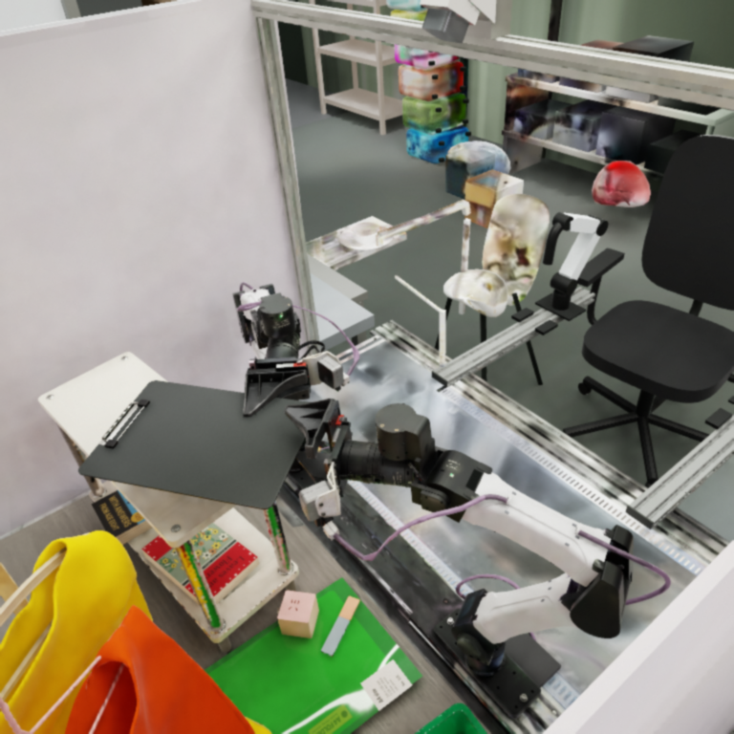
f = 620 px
Of the spot at (226,639) and the pink hanger at (5,711), the camera is closer to the pink hanger at (5,711).
Of the beige clothes hanger at (53,561) and the pink cube at (300,614), the camera is closer to the beige clothes hanger.
Of the green flat rectangular slab at (283,687) and the spot at (154,698), the camera is closer to the spot at (154,698).
Of the spot at (654,475) and the black clipboard at (215,430), the camera is closer to the black clipboard at (215,430).
Of the spot at (709,233) and the spot at (663,590), the camera is closer to the spot at (663,590).
